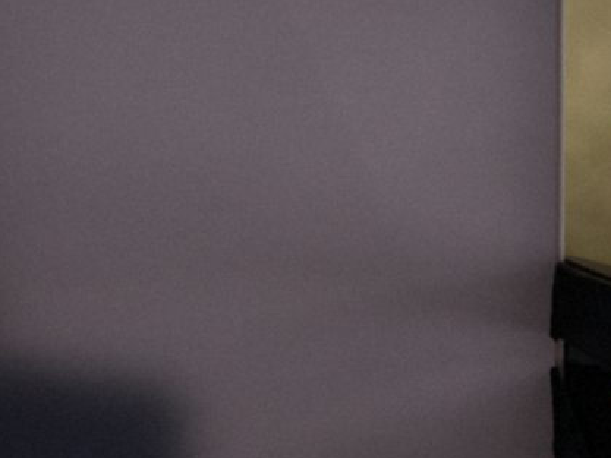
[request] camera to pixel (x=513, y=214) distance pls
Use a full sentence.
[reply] From where the picture was taken, pixel (x=513, y=214) is about 100 mm away.
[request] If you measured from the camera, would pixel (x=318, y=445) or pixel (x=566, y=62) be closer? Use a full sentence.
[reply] Of pixel (x=318, y=445) and pixel (x=566, y=62), the camera is closer to pixel (x=318, y=445).
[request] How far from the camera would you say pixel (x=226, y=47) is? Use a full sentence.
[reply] The image puts pixel (x=226, y=47) at a depth of 96 mm.
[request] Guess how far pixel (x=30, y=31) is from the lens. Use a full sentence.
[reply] From the lens, pixel (x=30, y=31) is about 95 mm away.
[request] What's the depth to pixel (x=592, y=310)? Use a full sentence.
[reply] The camera is separated from pixel (x=592, y=310) by 89 mm.
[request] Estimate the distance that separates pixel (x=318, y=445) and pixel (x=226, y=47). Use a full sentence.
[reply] The direct distance between pixel (x=318, y=445) and pixel (x=226, y=47) works out to 50 mm.
